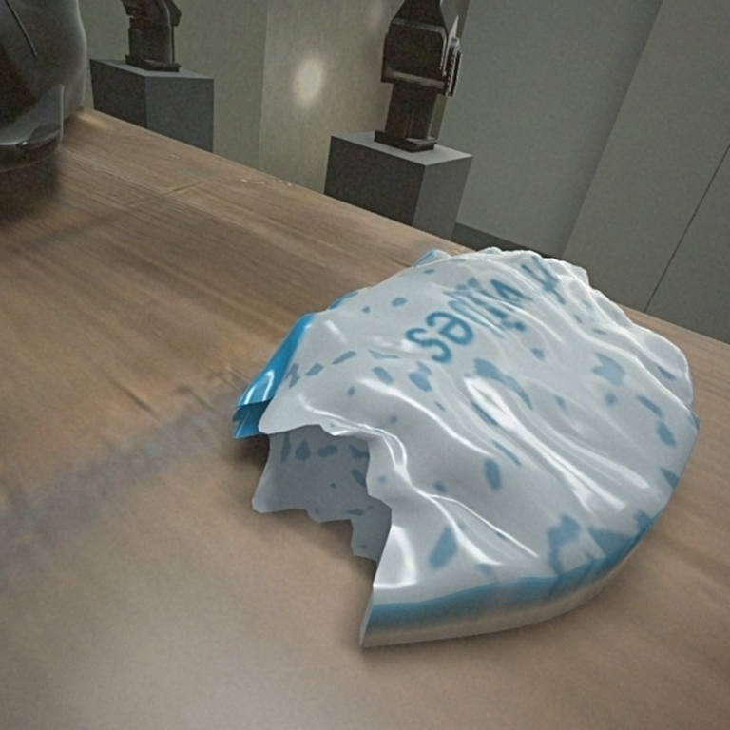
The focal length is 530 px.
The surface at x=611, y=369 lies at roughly 19.1 cm from the camera.
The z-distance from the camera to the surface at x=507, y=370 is 17.1 cm.
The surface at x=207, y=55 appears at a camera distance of 156.2 cm.
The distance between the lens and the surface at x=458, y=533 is 13.3 cm.
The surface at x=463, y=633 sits 13.6 cm from the camera.
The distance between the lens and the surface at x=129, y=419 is 18.4 cm.
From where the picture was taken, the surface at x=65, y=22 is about 39.4 cm away.
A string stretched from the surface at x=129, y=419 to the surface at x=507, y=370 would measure 12.9 cm.
